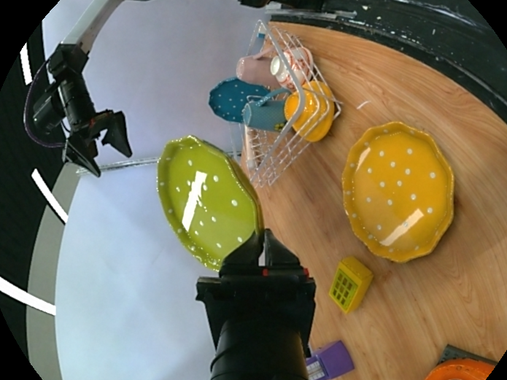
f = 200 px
fingertip distance (the white wire dish rack at (268, 154)): 0.22 m
the yellow plate at (397, 223) lateral position vs fingertips: 0.19 m right
the yellow block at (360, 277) lateral offset from jaws: 0.17 m right
